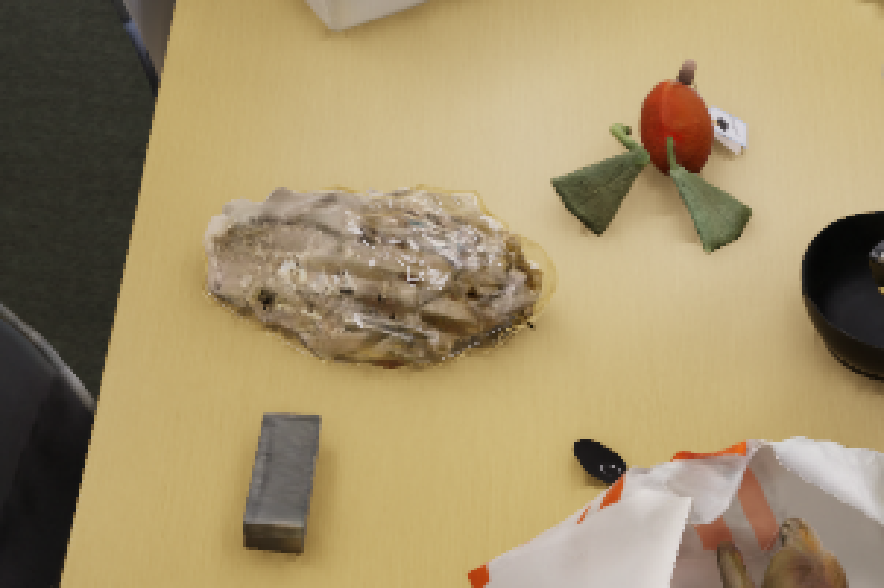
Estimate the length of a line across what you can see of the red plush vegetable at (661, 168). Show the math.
True size ≈ 15.3 cm
Opposite edges: (620, 123), (729, 242)
Apparent size = √((729 - 620)² + (242 - 123)²) = 161 px
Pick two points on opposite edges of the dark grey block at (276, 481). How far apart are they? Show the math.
True size ≈ 5.0 cm
Opposite edges: (252, 477), (312, 487)
Apparent size = √((312 - 252)² + (487 - 477)²) = 61 px
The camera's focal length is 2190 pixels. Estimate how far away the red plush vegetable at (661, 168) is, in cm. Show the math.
Distance = focal length · true size / apparent size = 2190 · 15.3 / 161 = 208.1 cm
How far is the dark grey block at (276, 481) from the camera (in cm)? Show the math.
Distance = focal length · true size / apparent size = 2190 · 5.0 / 61 = 179.5 cm
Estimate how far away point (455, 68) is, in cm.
211.2
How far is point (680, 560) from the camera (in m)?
1.735
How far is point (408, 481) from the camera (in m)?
1.769
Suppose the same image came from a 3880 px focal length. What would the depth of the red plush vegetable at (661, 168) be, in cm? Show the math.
Distance = focal length · true size / apparent size = 3880 · 15.3 / 161 = 368.7 cm
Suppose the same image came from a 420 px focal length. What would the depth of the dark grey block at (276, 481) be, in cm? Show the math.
Distance = focal length · true size / apparent size = 420 · 5.0 / 61 = 34.4 cm
